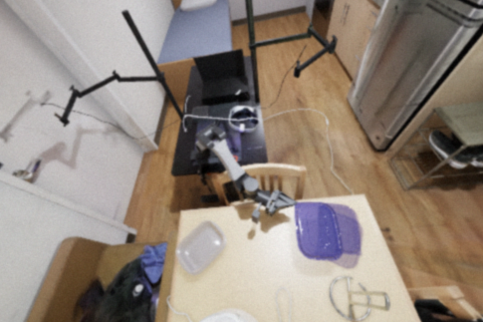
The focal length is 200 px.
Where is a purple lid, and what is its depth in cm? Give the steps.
Position in the image: (319, 236)
Endpoints: (296, 234), (339, 228)
Apparent size = sqrt((339 - 296)**2 + (234 - 228)**2) = 43 px
Physical size ~ 16.2 cm
Depth = focal length * physical size / apparent size = 200 * 16.2 / 43 = 75.3 cm
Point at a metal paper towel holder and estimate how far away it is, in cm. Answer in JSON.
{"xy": [366, 292], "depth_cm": 57.1}
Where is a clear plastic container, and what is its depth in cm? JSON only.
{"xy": [200, 244], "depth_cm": 87.3}
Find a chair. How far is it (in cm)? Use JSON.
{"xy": [457, 303], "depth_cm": 60.1}
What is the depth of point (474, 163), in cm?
124.3
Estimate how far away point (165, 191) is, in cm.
200.6
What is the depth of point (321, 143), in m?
2.02
